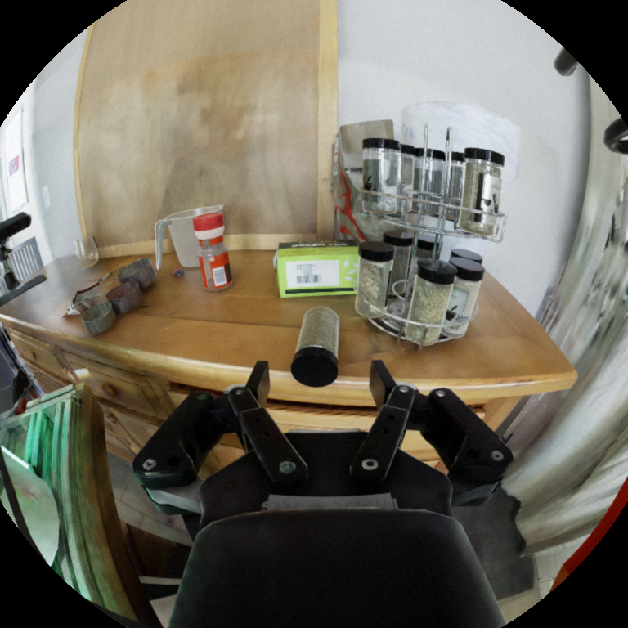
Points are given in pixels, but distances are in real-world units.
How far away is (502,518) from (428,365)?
1131mm

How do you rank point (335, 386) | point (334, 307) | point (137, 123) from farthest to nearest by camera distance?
1. point (137, 123)
2. point (334, 307)
3. point (335, 386)

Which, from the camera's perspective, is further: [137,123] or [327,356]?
[137,123]

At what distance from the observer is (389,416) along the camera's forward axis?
9.2 cm

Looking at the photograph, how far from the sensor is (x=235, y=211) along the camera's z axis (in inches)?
21.78

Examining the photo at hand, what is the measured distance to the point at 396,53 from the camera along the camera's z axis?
0.38 m

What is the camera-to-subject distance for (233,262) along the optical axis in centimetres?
52.9

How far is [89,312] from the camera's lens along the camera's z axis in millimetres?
317

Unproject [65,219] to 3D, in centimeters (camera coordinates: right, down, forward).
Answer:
(-119.4, -45.3, 72.0)

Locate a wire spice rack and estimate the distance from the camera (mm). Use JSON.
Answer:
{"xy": [398, 309], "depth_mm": 352}

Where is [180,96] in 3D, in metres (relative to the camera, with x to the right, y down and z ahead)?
(-0.338, -0.548, 0.403)

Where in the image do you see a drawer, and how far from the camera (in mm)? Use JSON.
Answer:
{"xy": [123, 384], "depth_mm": 404}

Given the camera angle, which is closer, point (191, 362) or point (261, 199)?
point (191, 362)

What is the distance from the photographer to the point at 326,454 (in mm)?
81

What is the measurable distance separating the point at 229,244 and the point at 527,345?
0.66 meters

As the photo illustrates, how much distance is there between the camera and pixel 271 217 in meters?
0.55

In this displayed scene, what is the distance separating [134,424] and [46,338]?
35.5cm

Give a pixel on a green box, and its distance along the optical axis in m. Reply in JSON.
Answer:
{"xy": [301, 262], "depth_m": 0.367}

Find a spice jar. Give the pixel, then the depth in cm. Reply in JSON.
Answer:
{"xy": [371, 284], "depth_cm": 29.5}

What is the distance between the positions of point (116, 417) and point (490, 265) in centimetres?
127.5

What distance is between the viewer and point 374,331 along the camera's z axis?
321mm

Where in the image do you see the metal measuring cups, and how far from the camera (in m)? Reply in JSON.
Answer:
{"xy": [143, 270], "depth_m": 0.407}
